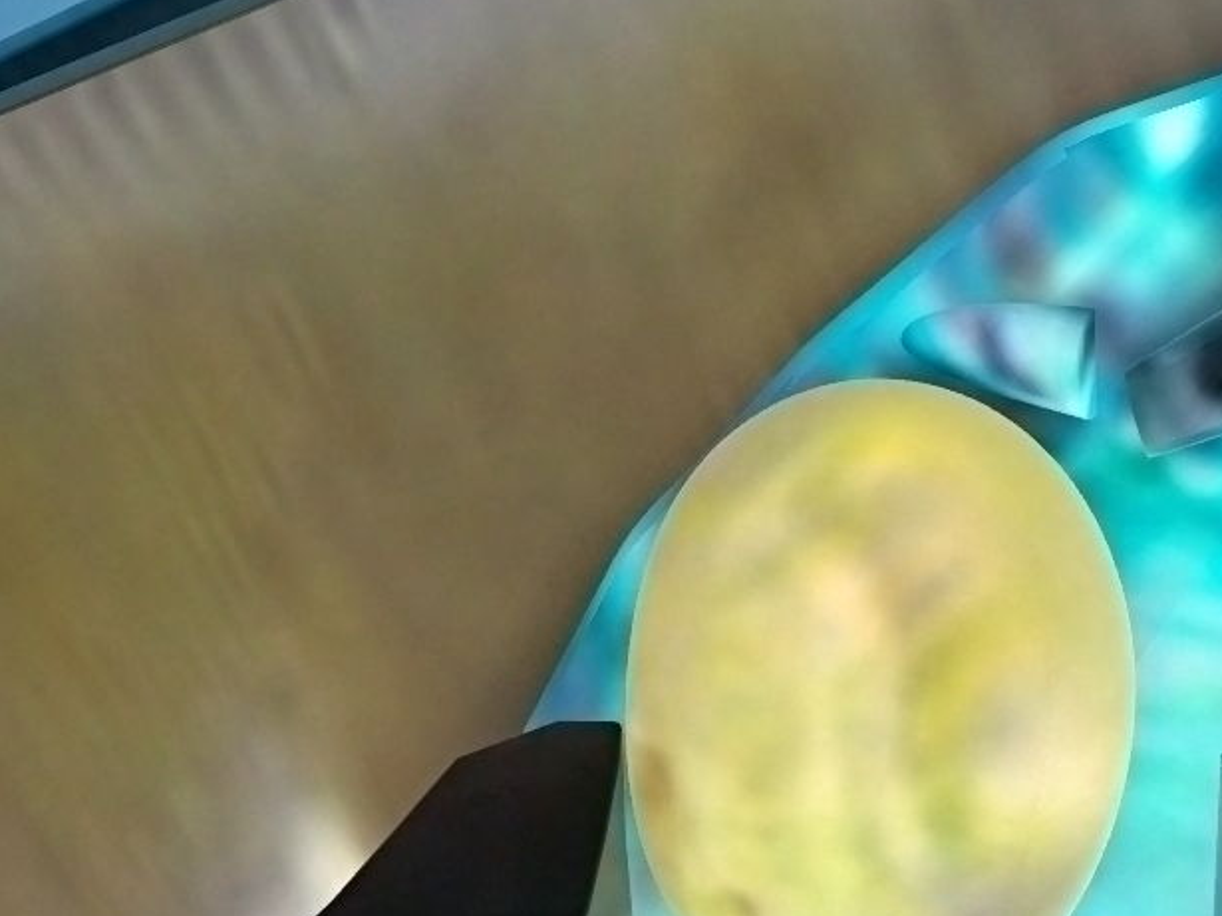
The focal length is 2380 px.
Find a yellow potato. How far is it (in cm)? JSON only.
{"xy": [807, 567], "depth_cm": 16.3}
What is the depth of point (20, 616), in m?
0.212
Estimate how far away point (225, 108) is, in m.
0.193
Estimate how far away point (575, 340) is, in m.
0.200
